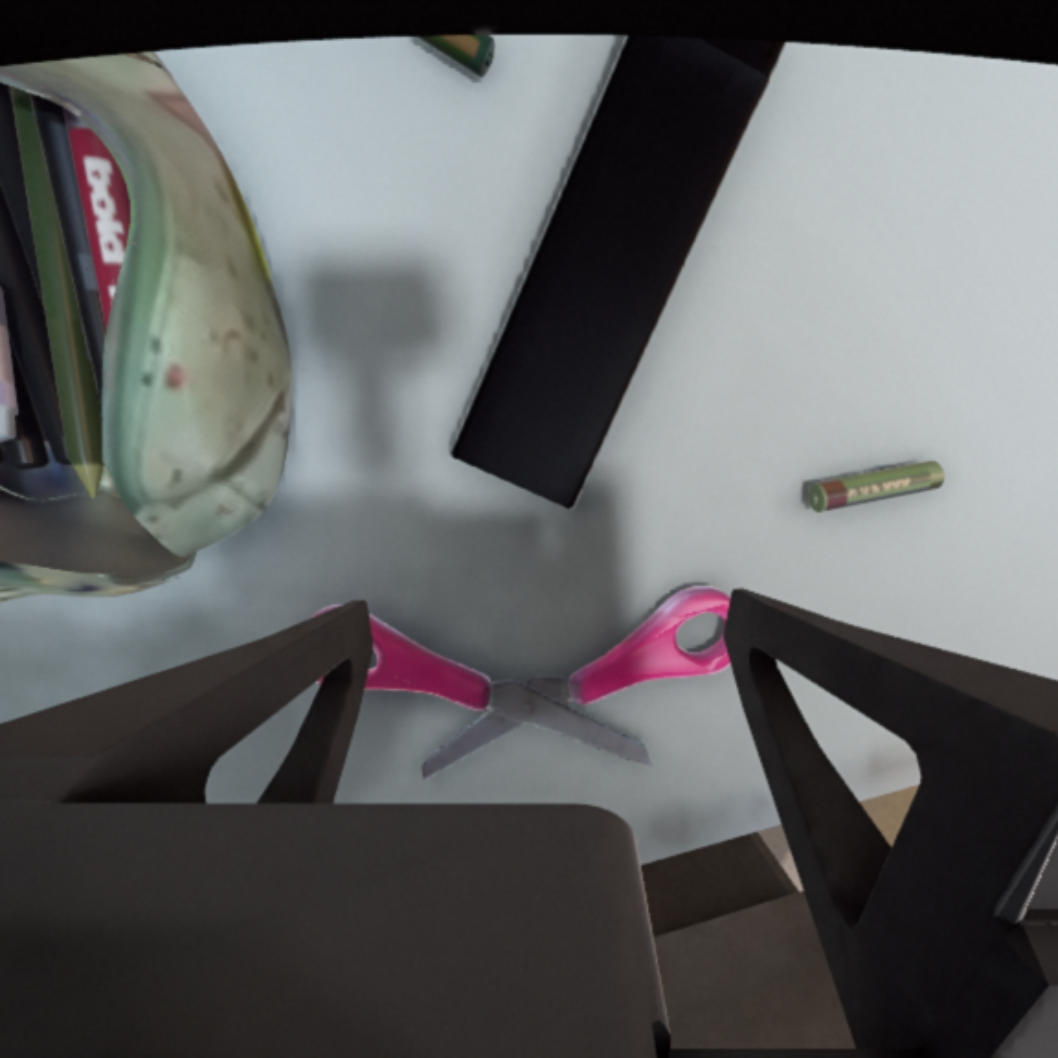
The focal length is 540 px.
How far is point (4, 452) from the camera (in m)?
0.171
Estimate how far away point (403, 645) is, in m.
0.183
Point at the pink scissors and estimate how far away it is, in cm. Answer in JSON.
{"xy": [395, 649], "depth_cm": 18.2}
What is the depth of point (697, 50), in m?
0.158
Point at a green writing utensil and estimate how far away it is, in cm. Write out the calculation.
Position in the image: (68, 379)
Opposite edges: (32, 106), (93, 497)
Size in the image = √((93 - 32)² + (497 - 106)²) = 396 px
Physical size ≈ 10.1 cm
Distance = focal length · physical size / size in the image = 540 · 10.1 / 396 = 13.8 cm
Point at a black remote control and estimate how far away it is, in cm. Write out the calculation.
Position in the image: (614, 281)
Opposite edges: (549, 218), (679, 277)
Size in the image = √((679 - 549)² + (277 - 218)²) = 143 px
Physical size ≈ 4.4 cm
Distance = focal length · physical size / size in the image = 540 · 4.4 / 143 = 16.6 cm
